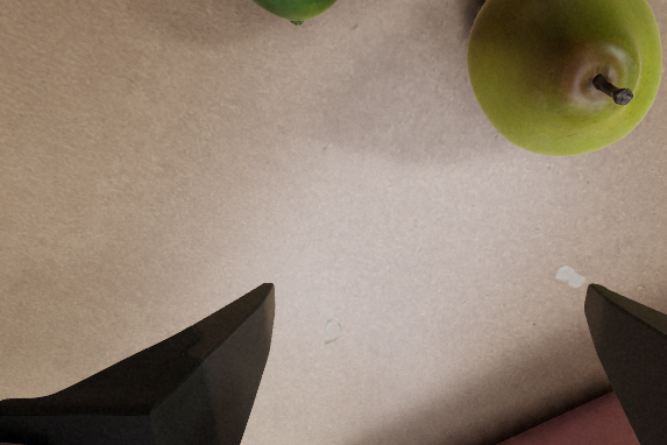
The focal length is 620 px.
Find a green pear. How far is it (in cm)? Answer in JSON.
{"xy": [562, 42], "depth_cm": 19.9}
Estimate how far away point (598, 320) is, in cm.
15.3
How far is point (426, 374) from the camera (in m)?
0.37
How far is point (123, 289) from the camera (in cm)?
34.7
